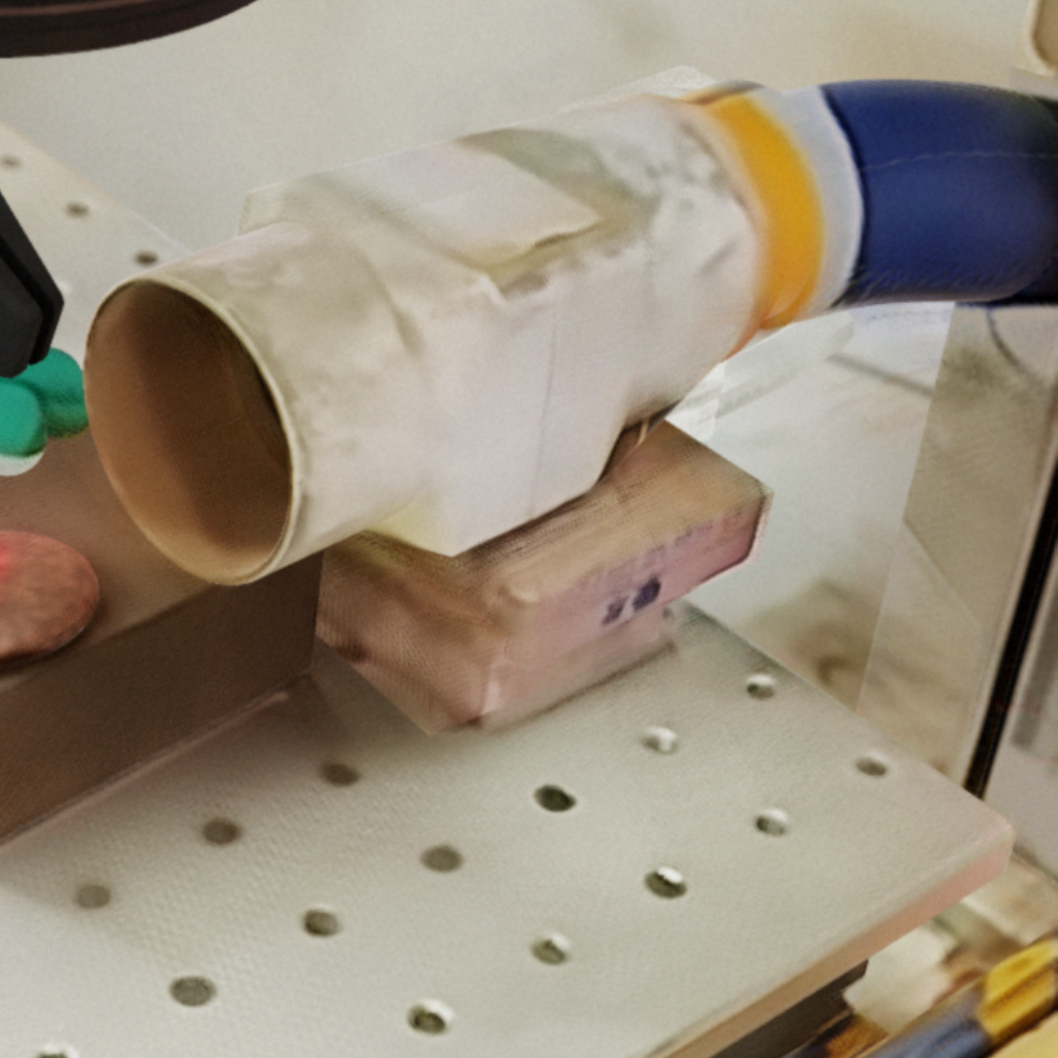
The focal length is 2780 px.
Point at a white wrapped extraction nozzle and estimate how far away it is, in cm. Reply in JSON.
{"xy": [499, 283], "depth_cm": 42.9}
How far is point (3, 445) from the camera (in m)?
0.460
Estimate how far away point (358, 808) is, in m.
0.449
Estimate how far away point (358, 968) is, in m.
0.419
